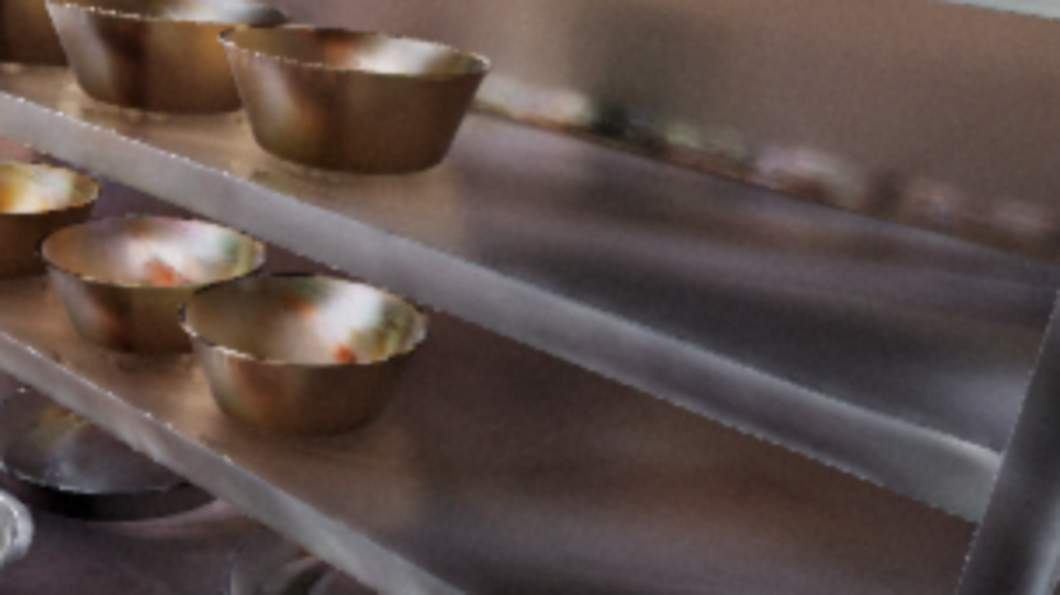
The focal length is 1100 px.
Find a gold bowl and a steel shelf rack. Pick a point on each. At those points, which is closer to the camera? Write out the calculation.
Gold bowl: pixel (362, 341), depth: about 69.4 cm
Steel shelf rack: pixel (634, 491), depth: about 61.0 cm
Depths: 61.0 < 69.4
Closer: steel shelf rack
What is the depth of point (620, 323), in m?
0.416
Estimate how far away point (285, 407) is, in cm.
59.3
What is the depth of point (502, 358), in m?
0.760
